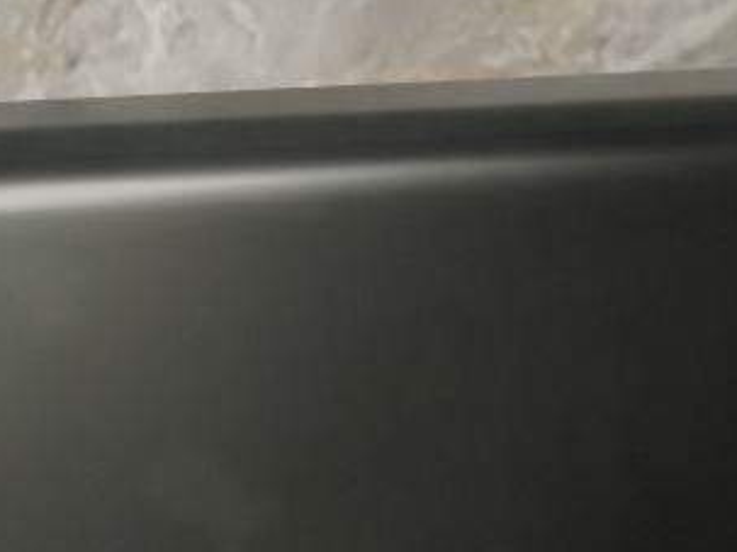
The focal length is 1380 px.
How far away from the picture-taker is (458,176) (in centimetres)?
7.0

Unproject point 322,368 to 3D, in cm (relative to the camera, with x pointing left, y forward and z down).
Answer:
(0.2, 7.2, 0.5)

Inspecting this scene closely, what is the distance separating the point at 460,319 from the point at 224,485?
15 mm

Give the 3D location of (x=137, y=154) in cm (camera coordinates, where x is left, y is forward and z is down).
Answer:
(1.2, 7.0, -0.6)

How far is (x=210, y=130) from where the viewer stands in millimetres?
71

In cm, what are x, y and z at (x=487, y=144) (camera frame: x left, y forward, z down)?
(-0.6, 7.0, -0.7)

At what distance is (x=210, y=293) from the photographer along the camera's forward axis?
0.07 metres

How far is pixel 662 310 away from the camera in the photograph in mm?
72

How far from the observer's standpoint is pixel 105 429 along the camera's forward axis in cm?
7.2

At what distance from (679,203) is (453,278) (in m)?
0.01

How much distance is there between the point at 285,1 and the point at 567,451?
113 mm

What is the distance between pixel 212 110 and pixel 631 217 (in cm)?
2.3

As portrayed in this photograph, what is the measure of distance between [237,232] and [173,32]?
11.2 centimetres

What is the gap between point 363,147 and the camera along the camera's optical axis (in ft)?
0.23

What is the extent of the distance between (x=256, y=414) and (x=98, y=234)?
13mm

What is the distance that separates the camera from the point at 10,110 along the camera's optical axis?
0.08 metres

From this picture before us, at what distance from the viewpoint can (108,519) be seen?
2.89 inches

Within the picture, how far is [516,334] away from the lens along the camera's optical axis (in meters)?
0.07
